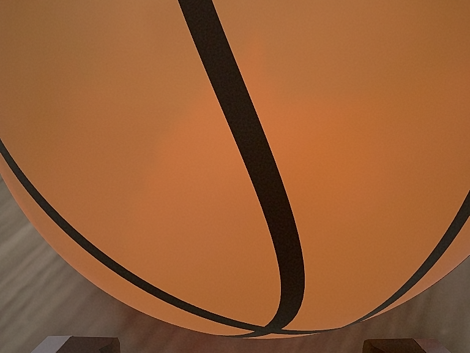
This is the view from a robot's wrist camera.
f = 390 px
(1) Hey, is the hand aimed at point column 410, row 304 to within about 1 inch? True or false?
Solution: false
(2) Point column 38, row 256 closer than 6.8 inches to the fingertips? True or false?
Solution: true
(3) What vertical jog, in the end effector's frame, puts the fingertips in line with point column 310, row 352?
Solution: Go 0.4 inches down.
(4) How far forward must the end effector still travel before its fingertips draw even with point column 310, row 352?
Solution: Something like 1.1 inches.
